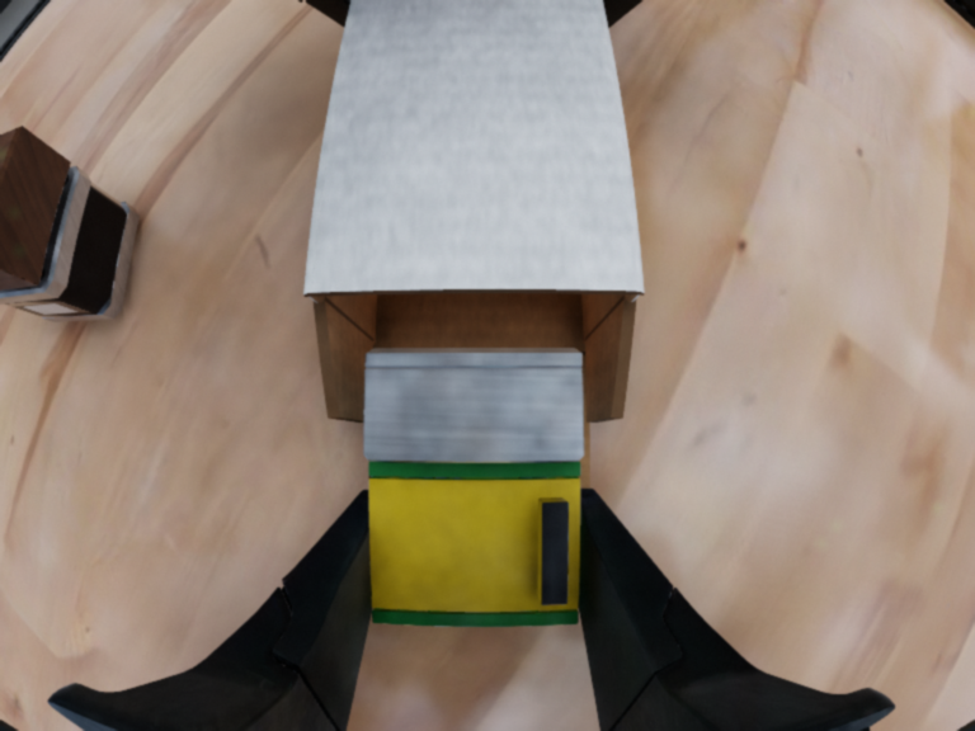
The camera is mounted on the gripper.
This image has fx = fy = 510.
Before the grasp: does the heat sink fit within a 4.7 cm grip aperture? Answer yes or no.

Yes.

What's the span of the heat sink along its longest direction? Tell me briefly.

It measures roughly 4 cm.

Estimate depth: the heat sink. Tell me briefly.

I'd estimate 9 cm.

